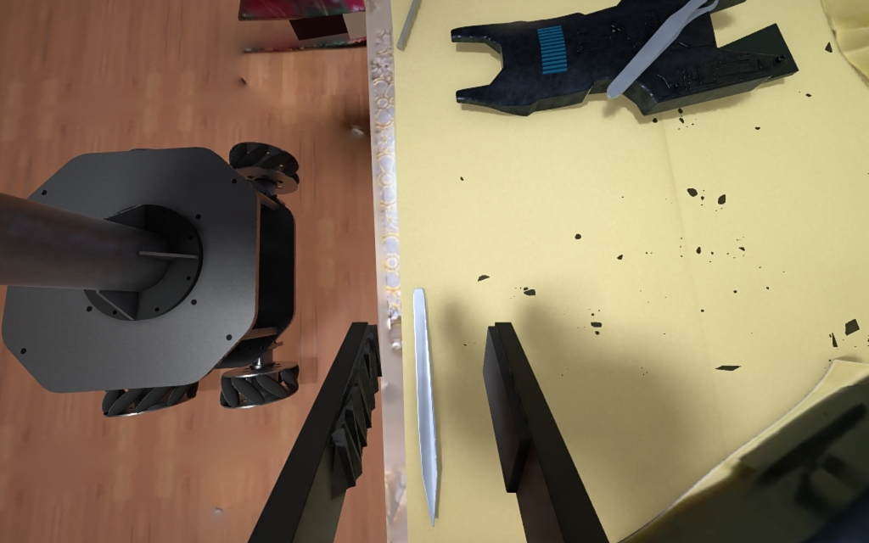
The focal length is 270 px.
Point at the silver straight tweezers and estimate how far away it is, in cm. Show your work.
Pixel: (427, 404)
Endpoints: (418, 288), (433, 526)
Apparent span = sqrt((433 - 418)**2 + (526 - 288)**2) = 238 px
Real span ~ 15.4 cm
Depth = focal length * real span / apparent span = 270 * 15.4 / 238 = 17.5 cm
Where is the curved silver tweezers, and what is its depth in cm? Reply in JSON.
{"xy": [690, 9], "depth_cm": 18.0}
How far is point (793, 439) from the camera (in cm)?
17.1
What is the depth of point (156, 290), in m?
0.556
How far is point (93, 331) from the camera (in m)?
0.555
